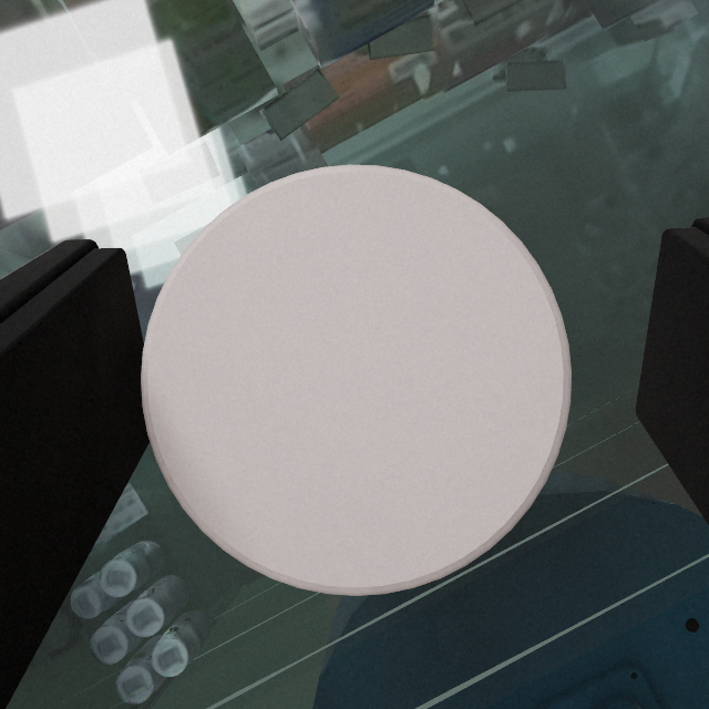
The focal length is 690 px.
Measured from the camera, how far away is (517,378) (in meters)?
0.06

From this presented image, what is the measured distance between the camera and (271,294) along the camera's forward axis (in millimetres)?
64

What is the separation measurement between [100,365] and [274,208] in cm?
2.2

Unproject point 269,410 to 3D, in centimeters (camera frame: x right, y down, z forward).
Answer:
(-0.8, 0.5, 6.3)

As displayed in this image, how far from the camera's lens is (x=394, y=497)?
0.204ft

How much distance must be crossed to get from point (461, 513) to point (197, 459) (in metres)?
0.03

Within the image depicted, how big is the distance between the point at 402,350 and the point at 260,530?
21 mm

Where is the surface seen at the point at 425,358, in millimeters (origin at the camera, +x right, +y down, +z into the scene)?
(7, 0, 63)

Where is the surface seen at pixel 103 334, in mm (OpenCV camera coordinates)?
(-24, -2, 67)

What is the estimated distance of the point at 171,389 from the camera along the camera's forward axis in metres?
0.06

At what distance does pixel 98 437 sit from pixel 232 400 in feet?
0.04

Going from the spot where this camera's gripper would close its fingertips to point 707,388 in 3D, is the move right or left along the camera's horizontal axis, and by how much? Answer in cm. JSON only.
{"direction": "right", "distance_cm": 2.8}

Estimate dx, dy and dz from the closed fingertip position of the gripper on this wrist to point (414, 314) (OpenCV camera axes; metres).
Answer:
(0.001, -0.001, -0.014)

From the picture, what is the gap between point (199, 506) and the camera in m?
0.06

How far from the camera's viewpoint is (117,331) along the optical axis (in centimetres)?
7.1

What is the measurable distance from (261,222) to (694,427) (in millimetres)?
45

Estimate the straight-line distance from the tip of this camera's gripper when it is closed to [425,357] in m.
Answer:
0.01

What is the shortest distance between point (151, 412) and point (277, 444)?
0.01m

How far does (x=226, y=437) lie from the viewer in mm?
63

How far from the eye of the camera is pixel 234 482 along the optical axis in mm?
63

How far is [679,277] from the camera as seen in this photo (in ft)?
0.22
